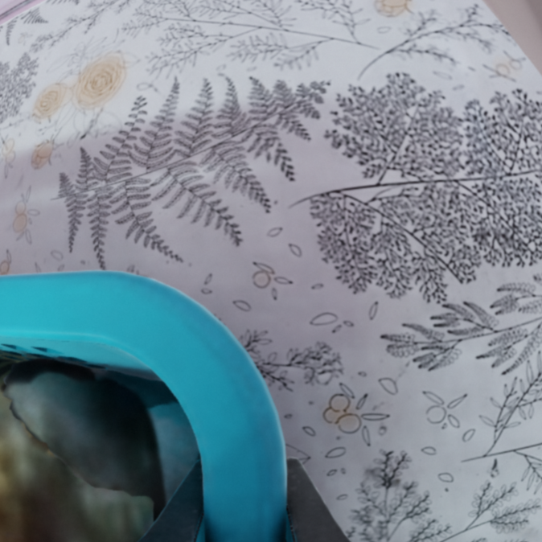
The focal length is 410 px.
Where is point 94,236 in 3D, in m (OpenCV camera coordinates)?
(-0.092, -0.018, 0.201)

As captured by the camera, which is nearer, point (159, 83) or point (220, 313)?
point (220, 313)

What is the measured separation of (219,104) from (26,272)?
0.144 metres

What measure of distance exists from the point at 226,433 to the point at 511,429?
0.139 metres

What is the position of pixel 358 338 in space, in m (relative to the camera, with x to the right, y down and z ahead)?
(0.036, 0.028, 0.165)

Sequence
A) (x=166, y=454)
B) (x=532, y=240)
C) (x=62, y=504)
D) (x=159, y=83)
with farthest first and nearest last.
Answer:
(x=159, y=83) > (x=532, y=240) > (x=166, y=454) > (x=62, y=504)

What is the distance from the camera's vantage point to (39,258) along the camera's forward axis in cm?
20.8

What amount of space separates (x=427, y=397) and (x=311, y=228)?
87 mm

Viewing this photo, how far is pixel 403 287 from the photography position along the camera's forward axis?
0.537 feet

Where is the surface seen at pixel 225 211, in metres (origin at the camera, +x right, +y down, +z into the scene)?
(-0.021, -0.027, 0.185)

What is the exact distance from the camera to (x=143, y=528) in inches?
3.44

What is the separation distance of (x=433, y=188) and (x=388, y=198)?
0.021 m

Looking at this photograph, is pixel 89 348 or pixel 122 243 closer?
pixel 89 348

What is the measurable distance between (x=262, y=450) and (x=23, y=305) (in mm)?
62

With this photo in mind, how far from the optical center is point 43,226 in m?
0.210

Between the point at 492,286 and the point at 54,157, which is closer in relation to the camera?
the point at 492,286

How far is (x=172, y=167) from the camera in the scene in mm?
195

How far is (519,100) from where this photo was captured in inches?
6.30

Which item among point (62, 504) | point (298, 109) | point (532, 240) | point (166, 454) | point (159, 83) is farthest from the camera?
point (159, 83)

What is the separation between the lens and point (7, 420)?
0.299 feet

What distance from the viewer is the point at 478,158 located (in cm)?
16.2

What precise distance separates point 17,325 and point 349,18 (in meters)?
0.203

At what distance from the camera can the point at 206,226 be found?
187mm
